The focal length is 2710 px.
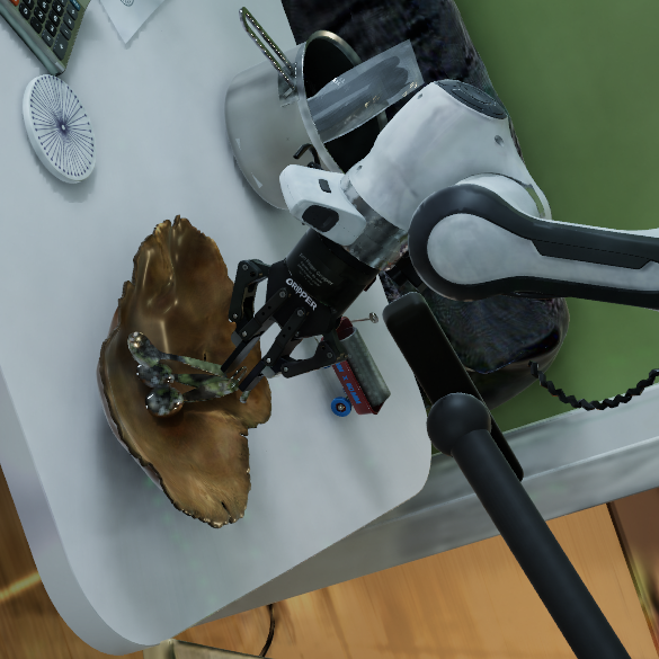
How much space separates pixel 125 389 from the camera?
7.942 feet

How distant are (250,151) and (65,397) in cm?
47.1

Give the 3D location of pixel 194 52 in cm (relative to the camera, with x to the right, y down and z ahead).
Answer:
(-13.8, -28.2, 275.6)

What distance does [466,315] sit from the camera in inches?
130.26

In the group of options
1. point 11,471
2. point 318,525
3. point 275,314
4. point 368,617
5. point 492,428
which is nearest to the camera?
point 492,428

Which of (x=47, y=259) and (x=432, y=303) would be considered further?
(x=432, y=303)

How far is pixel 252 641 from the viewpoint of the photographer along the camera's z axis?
395.4 centimetres

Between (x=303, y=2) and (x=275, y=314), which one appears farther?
(x=303, y=2)

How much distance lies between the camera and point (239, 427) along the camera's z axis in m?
2.520

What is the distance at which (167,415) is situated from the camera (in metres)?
2.467

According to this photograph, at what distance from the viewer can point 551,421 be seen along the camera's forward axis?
136.83 inches

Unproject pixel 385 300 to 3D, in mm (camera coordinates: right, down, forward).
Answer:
(62, -32, 2967)

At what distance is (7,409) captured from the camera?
2299 mm

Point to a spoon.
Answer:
(148, 353)

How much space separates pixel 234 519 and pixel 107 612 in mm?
177

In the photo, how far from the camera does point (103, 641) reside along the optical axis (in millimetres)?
2339

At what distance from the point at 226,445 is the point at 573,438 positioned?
3.446 feet

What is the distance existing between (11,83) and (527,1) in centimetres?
116.7

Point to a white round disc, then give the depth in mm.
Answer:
(52, 119), 2466 mm
